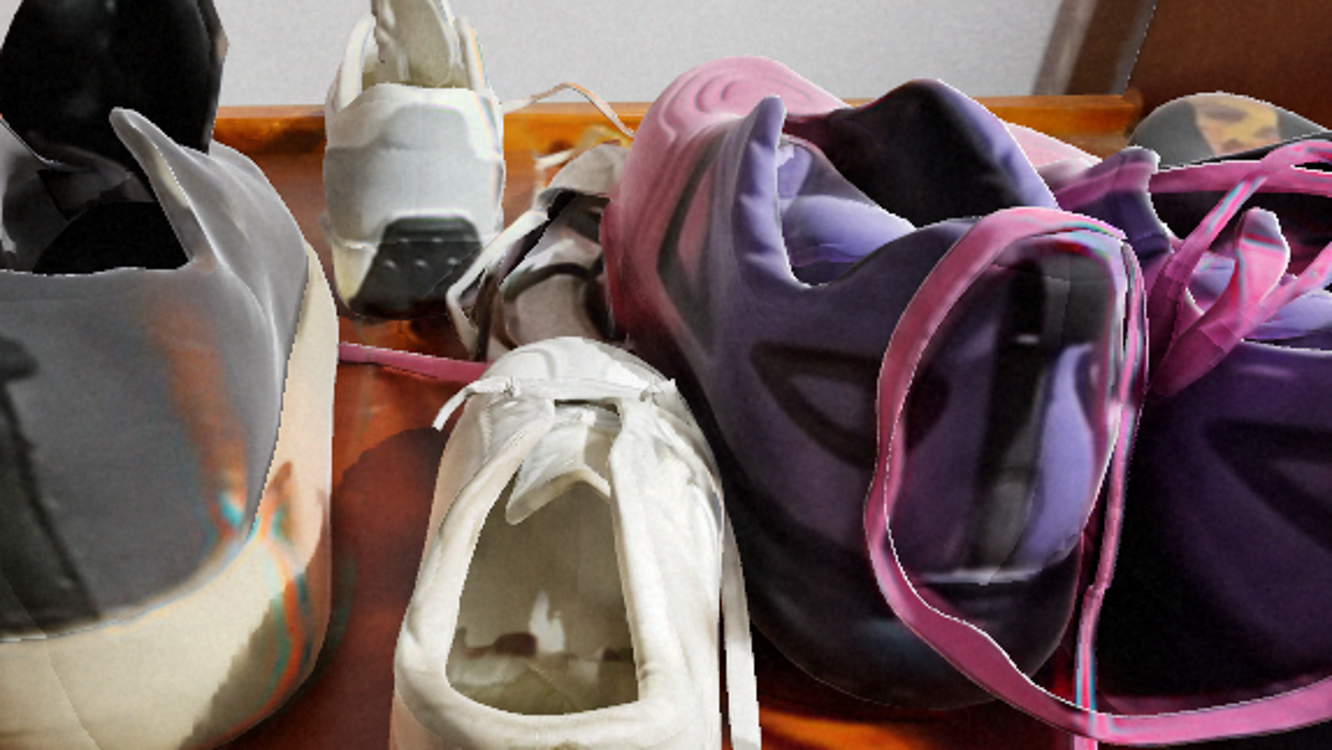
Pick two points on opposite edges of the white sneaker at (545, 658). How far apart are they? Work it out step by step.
Physical span ~ 5.9 cm
Edges: (394, 658), (717, 658)
Apparent span = 717 - 394 = 323 px
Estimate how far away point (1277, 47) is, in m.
0.501
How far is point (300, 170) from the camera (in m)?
0.499
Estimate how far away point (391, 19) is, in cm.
41.1
